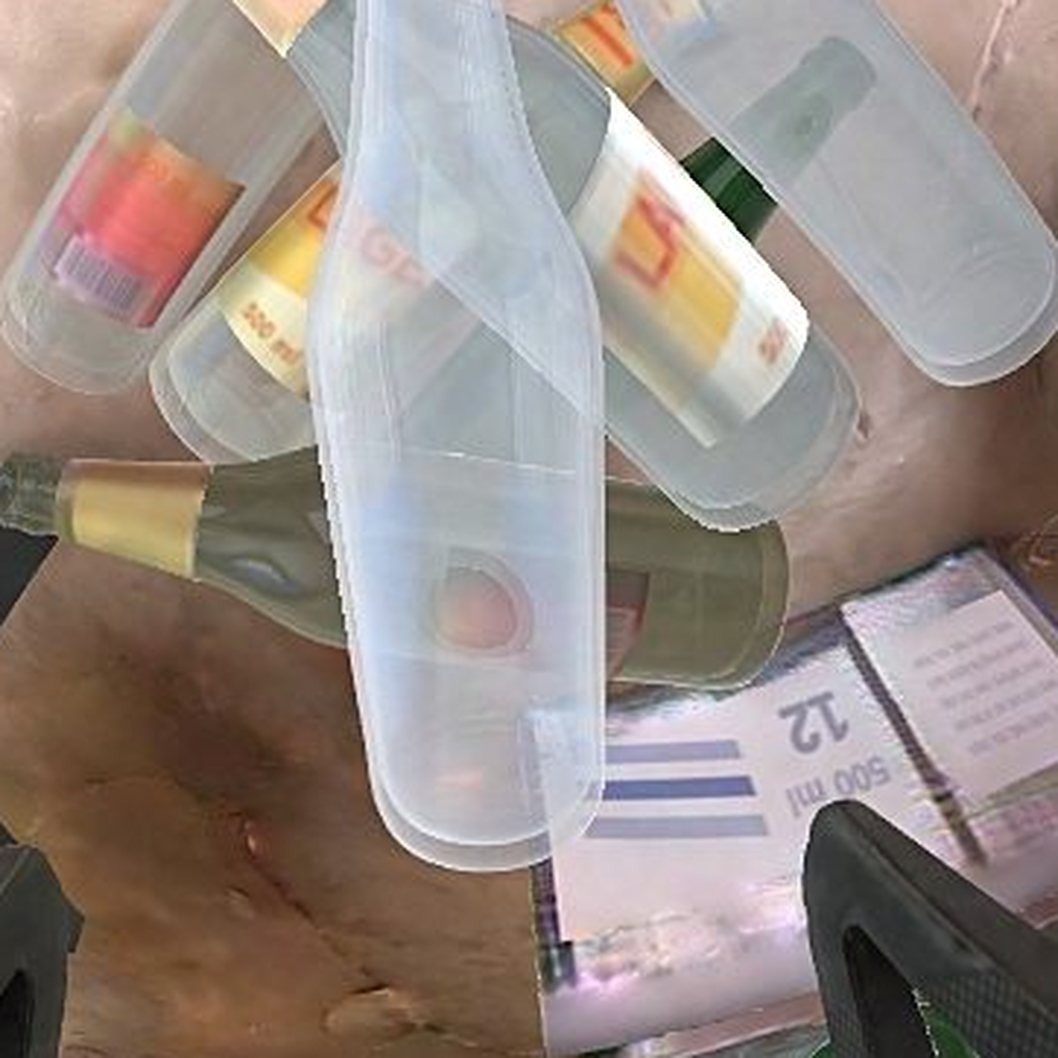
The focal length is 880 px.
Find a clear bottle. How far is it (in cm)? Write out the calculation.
Position in the image: (483, 515)
Edges: (304, 337), (599, 316)
Size in pixels = √((599 - 304)² + (337 - 316)²) = 296 px
Real size ≈ 6.5 cm
Depth = focal length × real size / size in pixels = 880 × 6.5 / 296 = 19.3 cm
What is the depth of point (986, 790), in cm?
30.9
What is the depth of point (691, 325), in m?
0.232
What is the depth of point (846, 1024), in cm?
8.3
